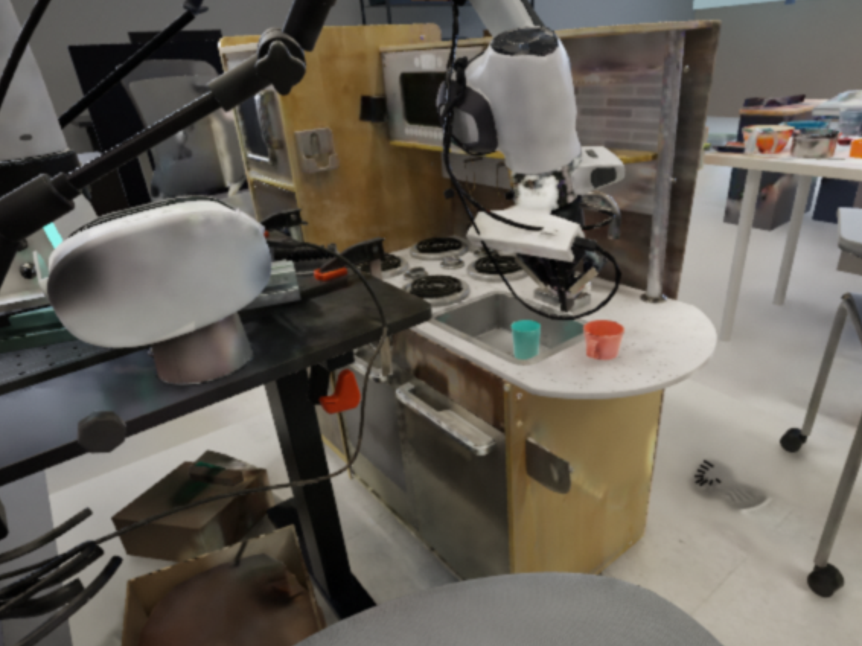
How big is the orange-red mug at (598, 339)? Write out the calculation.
Real size ≈ 5.2 cm
Opposite edges: (584, 339), (622, 339)
Apparent size = 622 − 584 = 38 px
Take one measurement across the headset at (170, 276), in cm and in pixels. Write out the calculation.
Real size ≈ 11.8 cm
Opposite edges: (147, 204), (189, 332)
Apparent size = √((189 − 147)² + (332 − 204)²) = 135 px
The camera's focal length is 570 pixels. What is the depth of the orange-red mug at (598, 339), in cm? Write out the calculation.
Depth = focal length × real size ÷ apparent size = 570 × 5.2 ÷ 38 = 78.0 cm
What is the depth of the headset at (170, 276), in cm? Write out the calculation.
Depth = focal length × real size ÷ apparent size = 570 × 11.8 ÷ 135 = 49.8 cm
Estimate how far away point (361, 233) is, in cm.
125.7
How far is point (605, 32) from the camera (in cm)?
76.4
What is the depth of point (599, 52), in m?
0.917
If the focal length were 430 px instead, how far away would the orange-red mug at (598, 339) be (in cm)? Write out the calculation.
Depth = focal length × real size ÷ apparent size = 430 × 5.2 ÷ 38 = 58.8 cm
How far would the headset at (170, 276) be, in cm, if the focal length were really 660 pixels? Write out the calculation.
Depth = focal length × real size ÷ apparent size = 660 × 11.8 ÷ 135 = 57.7 cm
